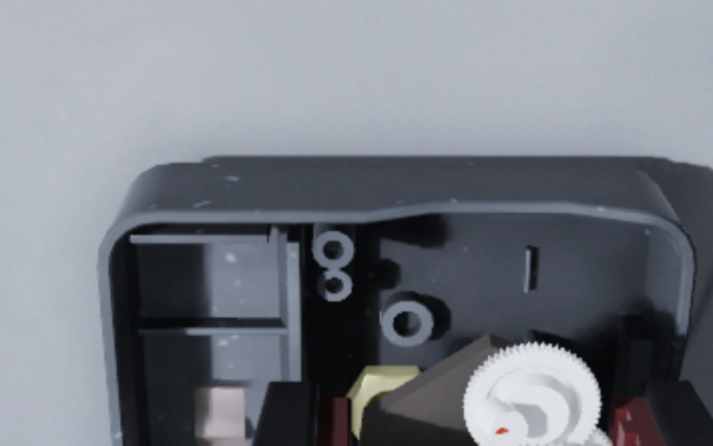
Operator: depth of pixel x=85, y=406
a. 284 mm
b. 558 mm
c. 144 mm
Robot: c
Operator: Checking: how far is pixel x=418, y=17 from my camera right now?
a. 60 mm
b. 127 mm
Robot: b
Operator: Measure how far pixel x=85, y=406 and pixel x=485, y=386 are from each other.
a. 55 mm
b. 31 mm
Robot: a
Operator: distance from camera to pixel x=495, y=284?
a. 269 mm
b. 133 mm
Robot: b
